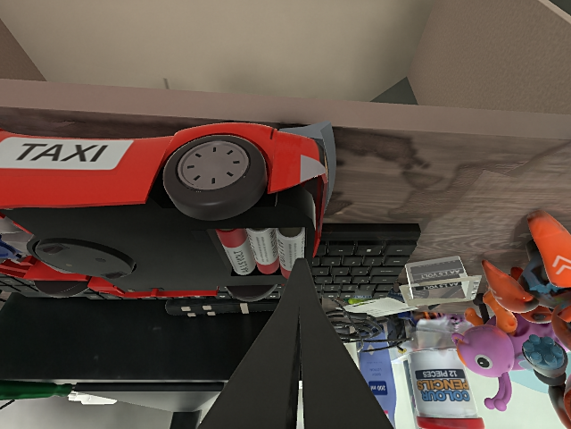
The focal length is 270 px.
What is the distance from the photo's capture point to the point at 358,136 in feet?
0.48

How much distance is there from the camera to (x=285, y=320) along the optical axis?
0.282ft

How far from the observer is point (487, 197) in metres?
0.18

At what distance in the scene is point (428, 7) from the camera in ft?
2.24

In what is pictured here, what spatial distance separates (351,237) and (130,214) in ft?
0.51

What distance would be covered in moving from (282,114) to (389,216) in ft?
0.40

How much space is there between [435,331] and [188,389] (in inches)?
14.49

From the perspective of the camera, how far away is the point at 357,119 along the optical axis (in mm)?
145

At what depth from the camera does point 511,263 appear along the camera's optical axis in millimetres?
269

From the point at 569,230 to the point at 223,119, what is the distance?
296 millimetres

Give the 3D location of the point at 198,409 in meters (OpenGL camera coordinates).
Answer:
(-0.121, -0.279, -0.392)

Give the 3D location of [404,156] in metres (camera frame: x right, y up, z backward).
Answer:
(0.074, 0.035, -0.156)

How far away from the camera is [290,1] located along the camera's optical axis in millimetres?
702

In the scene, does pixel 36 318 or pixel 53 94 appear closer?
pixel 53 94

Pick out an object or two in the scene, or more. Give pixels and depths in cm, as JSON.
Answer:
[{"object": "black cable", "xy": [353, 315], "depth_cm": 39.6}, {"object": "clear battery pack", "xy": [442, 271], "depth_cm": 25.3}]

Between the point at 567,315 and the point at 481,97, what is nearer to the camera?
the point at 567,315

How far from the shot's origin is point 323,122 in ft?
0.45

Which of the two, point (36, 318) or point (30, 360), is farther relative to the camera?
point (36, 318)
